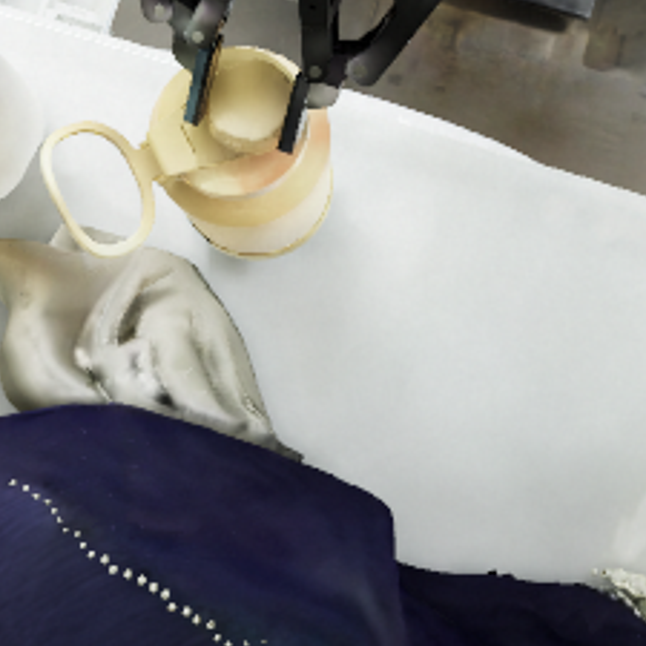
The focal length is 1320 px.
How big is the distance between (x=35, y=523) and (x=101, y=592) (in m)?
0.06

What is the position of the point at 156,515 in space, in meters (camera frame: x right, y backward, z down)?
(-0.094, -0.747, 0.108)

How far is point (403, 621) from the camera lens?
29.24 inches

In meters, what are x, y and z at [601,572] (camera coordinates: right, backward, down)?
(0.169, -0.846, 0.152)

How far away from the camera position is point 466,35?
2.02 metres

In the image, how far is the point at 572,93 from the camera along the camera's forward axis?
2.01 m

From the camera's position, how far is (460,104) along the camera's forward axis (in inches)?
79.16

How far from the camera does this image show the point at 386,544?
759 mm

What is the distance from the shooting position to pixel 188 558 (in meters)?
0.72

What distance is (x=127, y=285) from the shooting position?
32.52 inches

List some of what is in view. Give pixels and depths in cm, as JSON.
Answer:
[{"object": "beige cloth", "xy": [87, 314], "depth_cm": 82.4}]

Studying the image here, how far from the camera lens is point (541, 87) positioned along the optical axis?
2.01 metres

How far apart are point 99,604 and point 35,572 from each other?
1.74 inches
